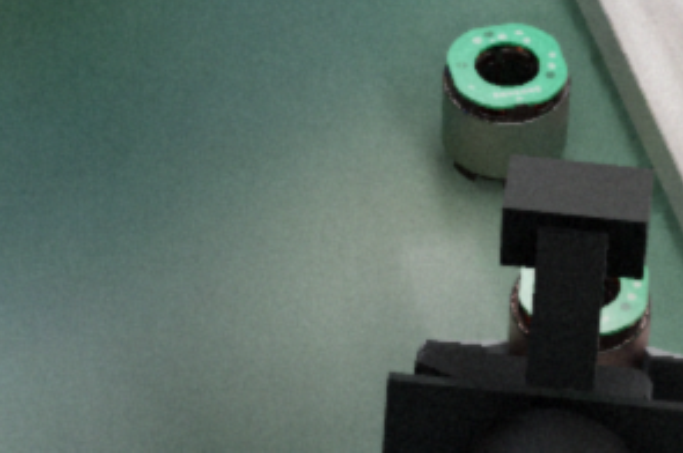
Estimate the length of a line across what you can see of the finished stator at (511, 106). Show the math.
Actual span ≈ 4.4 cm
Opposite edges: (442, 106), (568, 106)
Span in pixels = 568 − 442 = 126 px
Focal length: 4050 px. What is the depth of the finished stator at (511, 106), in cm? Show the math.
Distance from the camera = focal length × actual span ÷ span in pixels = 4050 × 4.4 ÷ 126 = 141.4 cm
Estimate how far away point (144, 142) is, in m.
1.447
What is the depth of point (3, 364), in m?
1.367
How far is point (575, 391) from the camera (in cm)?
119.9
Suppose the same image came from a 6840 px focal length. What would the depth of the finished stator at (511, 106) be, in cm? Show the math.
Distance from the camera = focal length × actual span ÷ span in pixels = 6840 × 4.4 ÷ 126 = 238.9 cm
